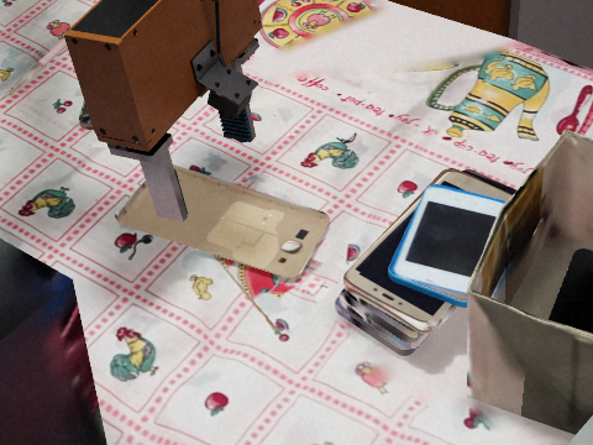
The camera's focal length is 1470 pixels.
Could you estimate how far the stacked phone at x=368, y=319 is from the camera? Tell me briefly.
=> The stacked phone at x=368, y=319 sits 41.0 inches from the camera.
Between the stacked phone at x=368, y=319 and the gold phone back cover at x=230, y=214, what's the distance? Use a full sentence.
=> The distance from the stacked phone at x=368, y=319 to the gold phone back cover at x=230, y=214 is 6.5 inches.
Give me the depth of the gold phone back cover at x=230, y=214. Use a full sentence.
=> The gold phone back cover at x=230, y=214 sits 45.1 inches from the camera.
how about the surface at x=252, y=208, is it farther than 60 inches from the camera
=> No.
